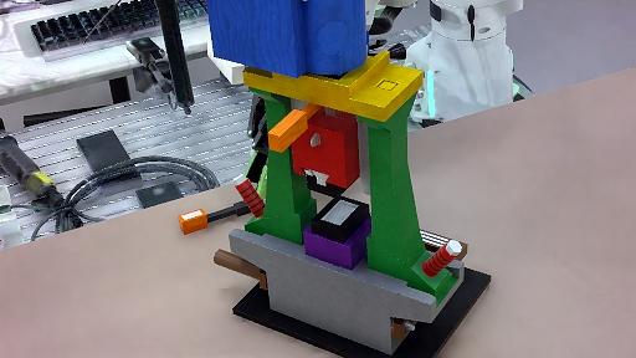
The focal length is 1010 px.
depth at the column at (x=408, y=252): 91.1 centimetres
depth at the grey base block at (x=336, y=321): 98.1 centimetres
depth at the point at (x=41, y=282): 110.1 centimetres
depth at the yellow bridge block at (x=358, y=98): 82.3 centimetres
